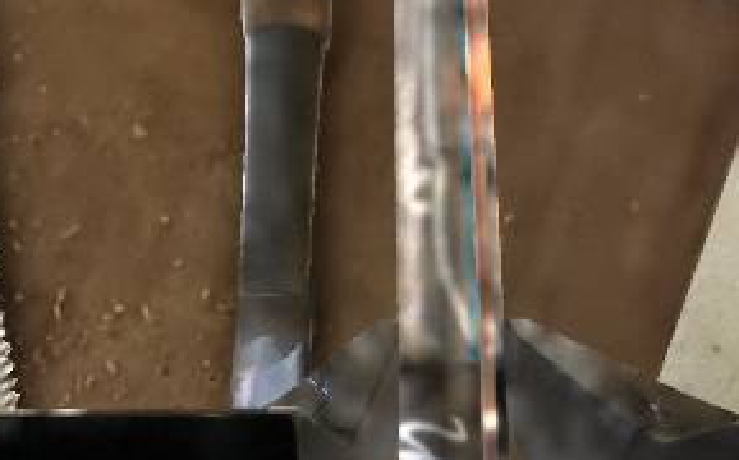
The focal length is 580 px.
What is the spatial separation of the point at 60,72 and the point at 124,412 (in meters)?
0.22

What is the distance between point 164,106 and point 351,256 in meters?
0.09

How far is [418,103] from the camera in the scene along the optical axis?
0.423 ft

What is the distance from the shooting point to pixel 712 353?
2.849 feet

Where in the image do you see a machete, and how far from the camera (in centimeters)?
[280, 167], 18.0 centimeters

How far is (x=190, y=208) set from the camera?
0.658 feet

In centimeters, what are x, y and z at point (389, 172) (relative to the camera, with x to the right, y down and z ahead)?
(0.7, -1.6, 19.4)

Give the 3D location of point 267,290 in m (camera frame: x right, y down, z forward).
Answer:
(-0.030, 0.020, 0.170)

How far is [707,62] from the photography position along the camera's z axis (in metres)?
0.19

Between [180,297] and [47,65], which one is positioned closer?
[180,297]

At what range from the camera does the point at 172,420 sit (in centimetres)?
3.7

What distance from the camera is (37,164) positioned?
0.22 meters

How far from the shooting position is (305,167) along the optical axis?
0.601 feet

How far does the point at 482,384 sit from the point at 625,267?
87 millimetres

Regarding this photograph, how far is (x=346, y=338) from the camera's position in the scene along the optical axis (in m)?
0.18

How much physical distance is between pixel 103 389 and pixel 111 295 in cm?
3.2
